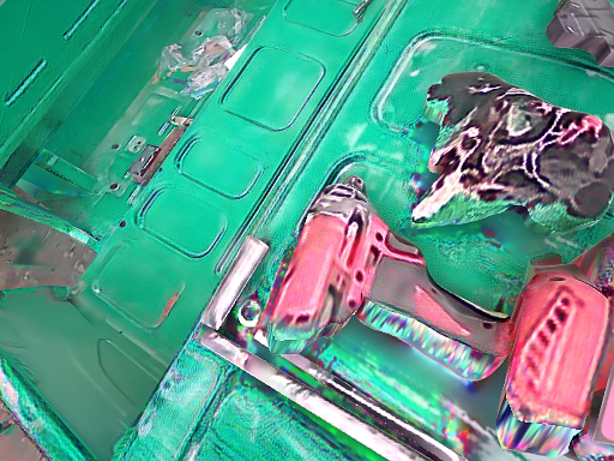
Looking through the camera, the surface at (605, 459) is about 6.8 inches away.
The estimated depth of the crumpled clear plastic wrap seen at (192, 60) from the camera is 47.8 inches.
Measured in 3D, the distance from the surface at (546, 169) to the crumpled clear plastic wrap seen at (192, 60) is 49.1 inches.
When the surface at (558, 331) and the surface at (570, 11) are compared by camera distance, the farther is the surface at (570, 11).
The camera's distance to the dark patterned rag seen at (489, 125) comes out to 10.3 inches.
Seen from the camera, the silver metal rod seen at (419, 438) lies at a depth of 9.7 inches.
